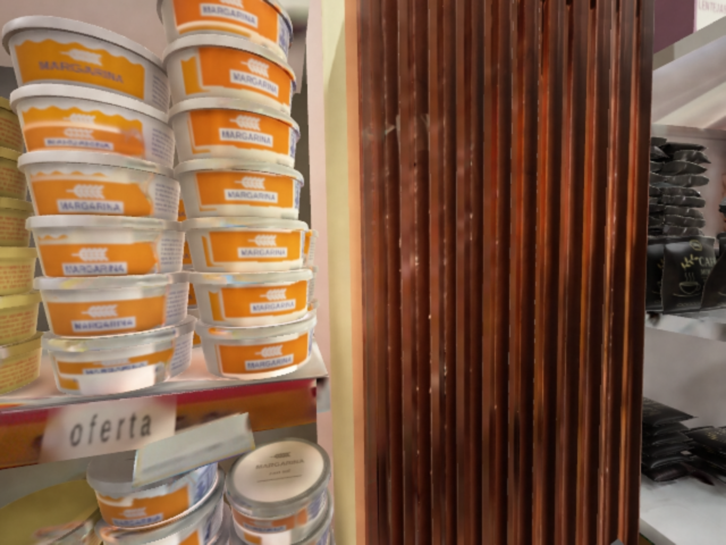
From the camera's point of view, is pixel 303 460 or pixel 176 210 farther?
pixel 303 460

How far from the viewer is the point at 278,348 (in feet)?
0.984

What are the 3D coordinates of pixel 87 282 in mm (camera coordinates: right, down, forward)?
(-213, 7, 255)

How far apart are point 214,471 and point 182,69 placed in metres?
0.388

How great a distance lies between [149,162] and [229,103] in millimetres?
86

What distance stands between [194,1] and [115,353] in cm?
29.1

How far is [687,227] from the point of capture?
64.4cm

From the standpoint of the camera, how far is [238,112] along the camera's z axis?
275 millimetres

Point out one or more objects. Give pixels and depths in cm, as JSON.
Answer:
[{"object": "margarine tub", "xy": [268, 505], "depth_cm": 32.2}]

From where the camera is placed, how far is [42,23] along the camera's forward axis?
0.789 feet

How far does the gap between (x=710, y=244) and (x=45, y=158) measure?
87.2 centimetres

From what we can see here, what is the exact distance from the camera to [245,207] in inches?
11.17

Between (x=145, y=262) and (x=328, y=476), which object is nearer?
(x=145, y=262)

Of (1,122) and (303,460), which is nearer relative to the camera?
(1,122)

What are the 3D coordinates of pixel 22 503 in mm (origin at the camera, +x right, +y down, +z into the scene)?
(-331, 224, 320)

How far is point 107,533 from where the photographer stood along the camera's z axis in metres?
0.291

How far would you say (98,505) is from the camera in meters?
0.315

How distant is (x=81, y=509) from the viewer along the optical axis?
311 mm
